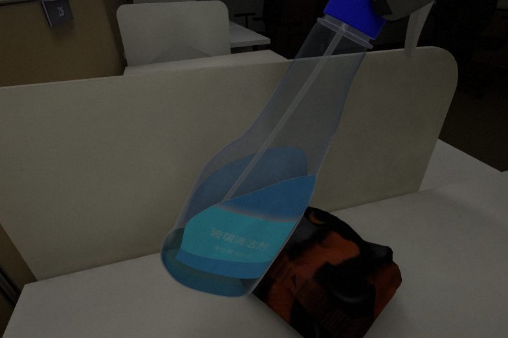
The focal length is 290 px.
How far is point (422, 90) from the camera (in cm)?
36.4
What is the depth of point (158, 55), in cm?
154.7
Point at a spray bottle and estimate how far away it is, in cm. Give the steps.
Location: (276, 169)
Opposite edges: (196, 291), (345, 23)
Apparent span = sqrt((345 - 196)**2 + (291 - 23)**2) = 307 px
Real span ~ 20.7 cm
Distance = focal length * real span / apparent span = 290 * 20.7 / 307 = 19.6 cm
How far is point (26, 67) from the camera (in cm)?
51.3
